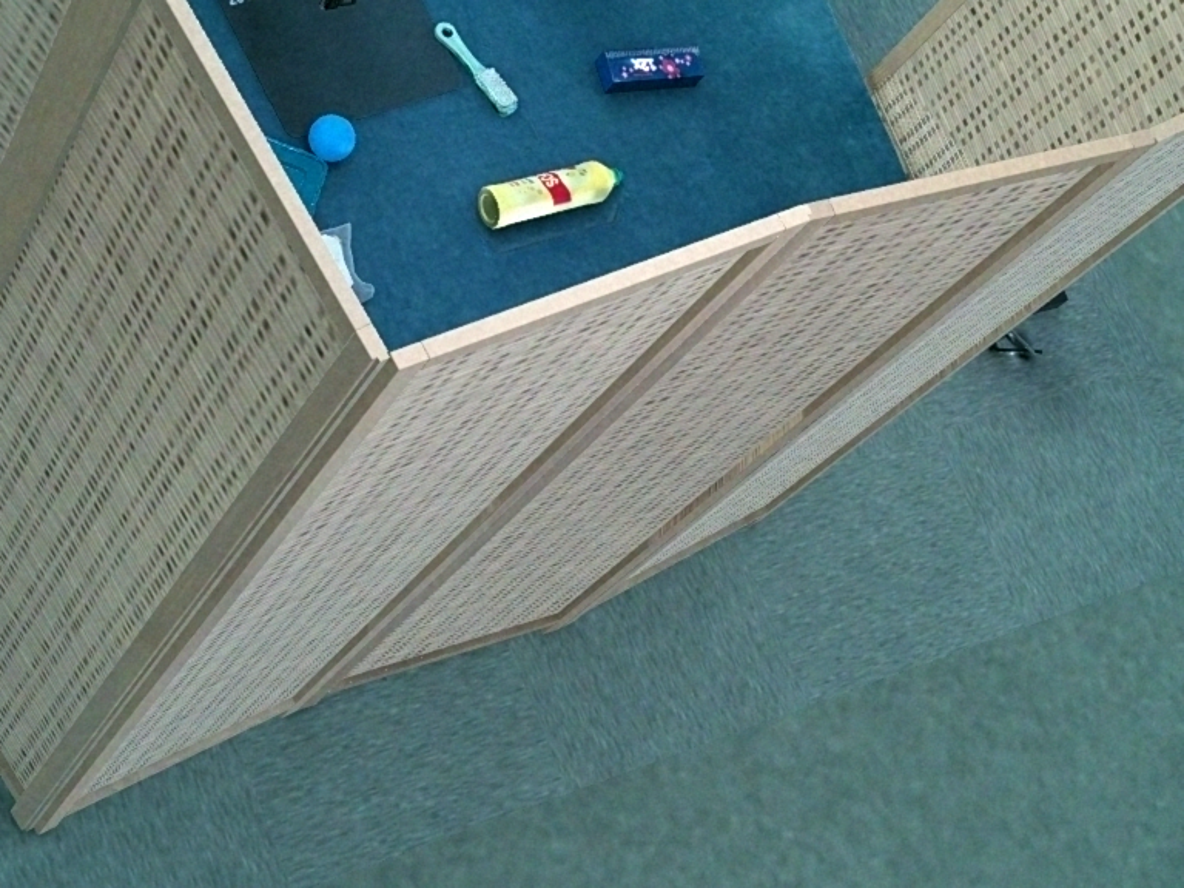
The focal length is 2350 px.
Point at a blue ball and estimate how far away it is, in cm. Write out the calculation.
Position in the image: (322, 139)
Edges: (308, 138), (354, 138)
Size in pixels = 354 − 308 = 46 px
Real size ≈ 6.2 cm
Depth = focal length × real size ÷ size in pixels = 2350 × 6.2 ÷ 46 = 316.7 cm
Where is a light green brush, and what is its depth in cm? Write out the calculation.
Position in the image: (494, 88)
Edges: (441, 23), (512, 112)
Size in pixels = √((512 − 441)² + (112 − 23)²) = 114 px
Real size ≈ 16.5 cm
Depth = focal length × real size ÷ size in pixels = 2350 × 16.5 ÷ 114 = 340.1 cm
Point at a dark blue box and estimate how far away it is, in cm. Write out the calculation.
Position in the image: (680, 67)
Edges: (598, 72), (701, 64)
Size in pixels = √((701 − 598)² + (72 − 64)²) = 103 px
Real size ≈ 16.2 cm
Depth = focal length × real size ÷ size in pixels = 2350 × 16.2 ÷ 103 = 369.6 cm
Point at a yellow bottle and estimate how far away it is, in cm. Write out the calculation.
Position in the image: (566, 191)
Edges: (479, 210), (611, 177)
Size in pixels = √((611 − 479)² + (210 − 177)²) = 136 px
Real size ≈ 20.0 cm
Depth = focal length × real size ÷ size in pixels = 2350 × 20.0 ÷ 136 = 345.6 cm
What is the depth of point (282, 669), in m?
3.33
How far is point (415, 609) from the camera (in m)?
3.33
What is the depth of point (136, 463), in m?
2.59
